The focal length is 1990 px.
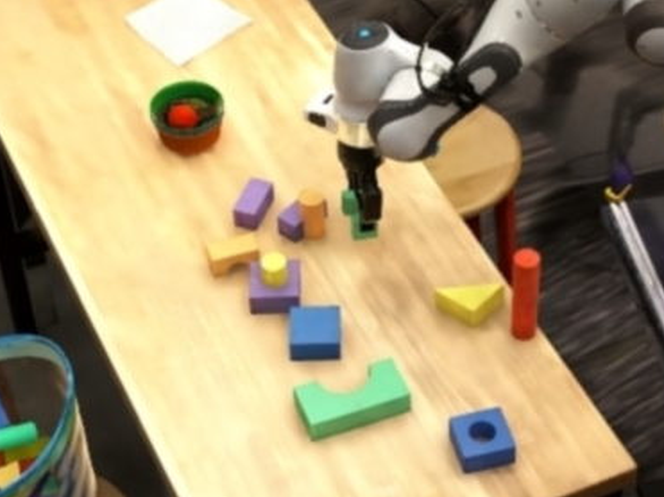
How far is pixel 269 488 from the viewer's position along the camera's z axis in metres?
2.752

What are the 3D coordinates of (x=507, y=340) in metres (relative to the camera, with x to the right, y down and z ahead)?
(0.258, 0.136, 2.927)

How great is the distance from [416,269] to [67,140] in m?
0.644

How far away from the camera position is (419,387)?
287.0 centimetres

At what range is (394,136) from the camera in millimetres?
2731

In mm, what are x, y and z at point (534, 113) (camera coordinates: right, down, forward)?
(480, -320, 4741)

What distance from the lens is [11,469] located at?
9.802 feet

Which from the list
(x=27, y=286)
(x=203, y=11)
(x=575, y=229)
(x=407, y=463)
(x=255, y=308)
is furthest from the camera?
(x=575, y=229)

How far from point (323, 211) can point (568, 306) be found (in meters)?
1.365

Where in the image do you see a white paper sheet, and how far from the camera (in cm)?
[181, 36], 343.3 cm

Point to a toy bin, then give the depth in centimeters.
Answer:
(36, 399), 313.2 centimeters

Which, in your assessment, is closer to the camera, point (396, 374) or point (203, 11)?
point (396, 374)

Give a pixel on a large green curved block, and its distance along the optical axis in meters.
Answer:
(314,410), 2.798 meters

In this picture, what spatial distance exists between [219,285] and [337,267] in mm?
183

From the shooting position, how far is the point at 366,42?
2776mm

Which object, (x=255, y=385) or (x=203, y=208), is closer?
(x=255, y=385)

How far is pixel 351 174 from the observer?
3007 mm

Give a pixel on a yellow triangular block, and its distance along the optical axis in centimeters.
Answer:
[476,301], 293.0 centimeters

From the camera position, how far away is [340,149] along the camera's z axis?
2.921 m

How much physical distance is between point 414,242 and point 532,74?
6.069 feet

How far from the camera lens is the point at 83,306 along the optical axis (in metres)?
3.006

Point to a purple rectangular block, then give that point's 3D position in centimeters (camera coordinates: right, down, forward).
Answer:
(249,211), at (-12.8, -5.7, 307.9)
